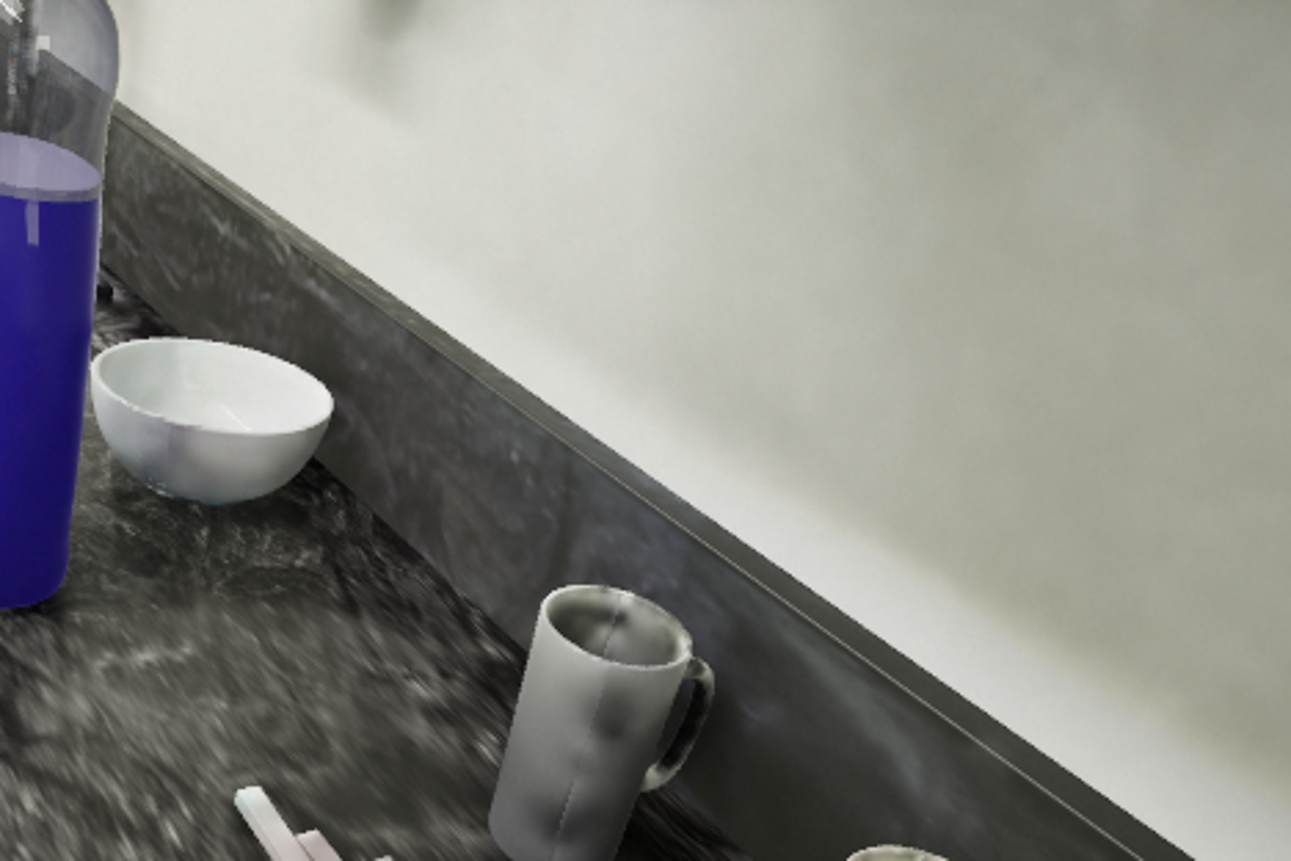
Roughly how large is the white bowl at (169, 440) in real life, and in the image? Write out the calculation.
Physical size ≈ 11.0 cm
Opposite edges: (97, 422), (328, 422)
Apparent size = 328 - 97 = 231 px
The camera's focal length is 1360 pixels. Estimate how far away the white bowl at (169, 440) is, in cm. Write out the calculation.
Depth = focal length × physical size / apparent size = 1360 × 11.0 / 231 = 64.8 cm
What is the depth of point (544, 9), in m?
0.61
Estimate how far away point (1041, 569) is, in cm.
44.4
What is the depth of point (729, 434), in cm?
54.4
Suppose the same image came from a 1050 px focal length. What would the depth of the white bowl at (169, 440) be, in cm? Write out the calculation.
Depth = focal length × physical size / apparent size = 1050 × 11.0 / 231 = 50.0 cm
